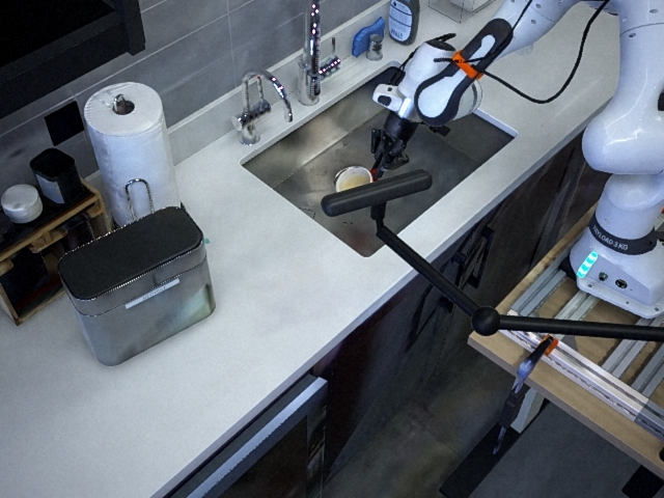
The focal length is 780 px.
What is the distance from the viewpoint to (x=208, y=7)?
1.62m

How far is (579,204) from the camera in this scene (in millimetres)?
2372

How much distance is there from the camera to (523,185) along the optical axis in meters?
1.89

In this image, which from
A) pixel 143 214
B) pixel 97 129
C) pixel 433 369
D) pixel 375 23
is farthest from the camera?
pixel 433 369

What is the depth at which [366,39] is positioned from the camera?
6.763ft

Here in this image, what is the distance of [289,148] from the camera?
6.429 feet

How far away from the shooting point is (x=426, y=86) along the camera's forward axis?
63.42 inches

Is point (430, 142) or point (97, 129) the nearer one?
point (97, 129)

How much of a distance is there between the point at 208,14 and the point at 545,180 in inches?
37.79

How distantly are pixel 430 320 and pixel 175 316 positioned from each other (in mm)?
745

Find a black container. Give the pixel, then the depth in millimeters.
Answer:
[58,169], 1489 millimeters

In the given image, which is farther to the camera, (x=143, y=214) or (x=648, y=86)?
(x=143, y=214)

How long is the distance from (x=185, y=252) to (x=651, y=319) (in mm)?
930

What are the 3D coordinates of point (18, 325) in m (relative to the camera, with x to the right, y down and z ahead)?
(-0.613, 0.149, 1.520)

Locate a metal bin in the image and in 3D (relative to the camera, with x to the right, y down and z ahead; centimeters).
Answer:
(110, 287), at (-37.6, 6.6, 132.1)

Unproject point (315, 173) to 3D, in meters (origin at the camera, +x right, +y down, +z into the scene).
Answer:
(-0.042, -0.197, 2.044)

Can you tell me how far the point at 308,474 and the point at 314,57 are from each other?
92.6 cm

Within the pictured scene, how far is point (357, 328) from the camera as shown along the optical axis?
5.244ft

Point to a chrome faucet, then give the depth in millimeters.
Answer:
[241, 122], 1797 millimeters

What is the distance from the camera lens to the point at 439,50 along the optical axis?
1667mm
